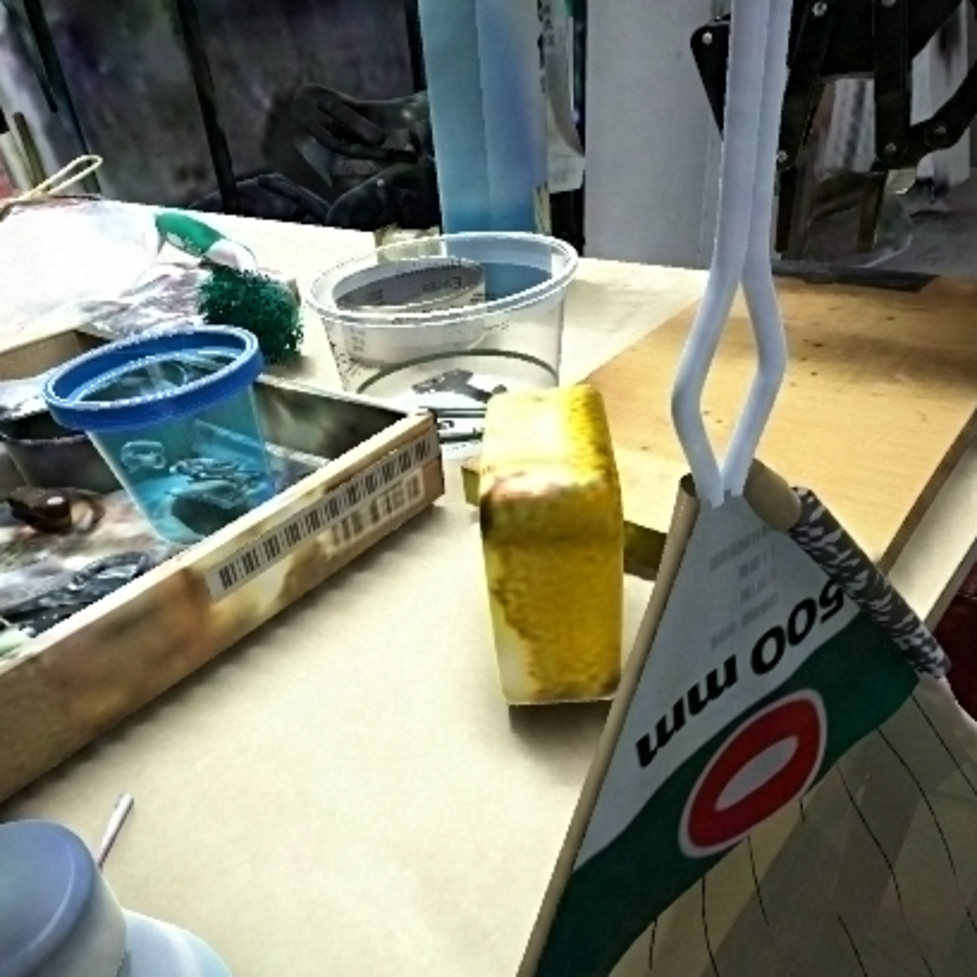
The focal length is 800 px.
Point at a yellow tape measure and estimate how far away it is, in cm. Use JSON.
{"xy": [560, 509], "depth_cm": 17.8}
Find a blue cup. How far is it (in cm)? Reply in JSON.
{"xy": [187, 421], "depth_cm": 26.1}
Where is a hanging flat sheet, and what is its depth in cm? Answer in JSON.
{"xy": [751, 956], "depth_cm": 11.0}
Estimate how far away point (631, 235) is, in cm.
202.3
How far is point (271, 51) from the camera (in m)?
1.654
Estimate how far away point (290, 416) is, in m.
0.333
